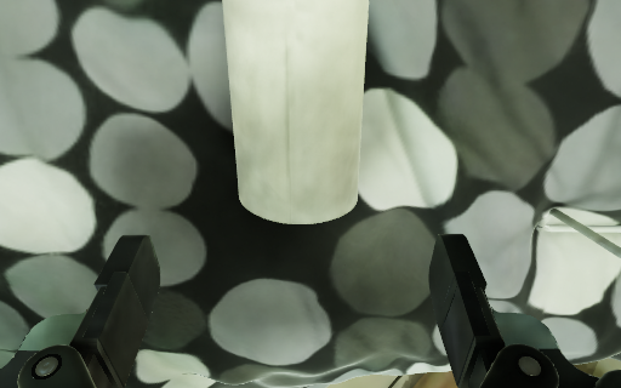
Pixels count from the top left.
- Is the white wire rack at (557, 214) less than 9 inches out from the lens? (Y/N)
- N.
- I want the one farther from the camera, the spot at pixel (317, 347) or the lint roller at (302, 47). Answer in a sentence.
- For the spot at pixel (317, 347) versus the lint roller at (302, 47), the deeper object is the spot at pixel (317, 347).
- How far is the spot at pixel (303, 351) from me, looking through this camera? Answer in a sentence.
- The camera sees the spot at pixel (303, 351) at a depth of 12.7 inches.
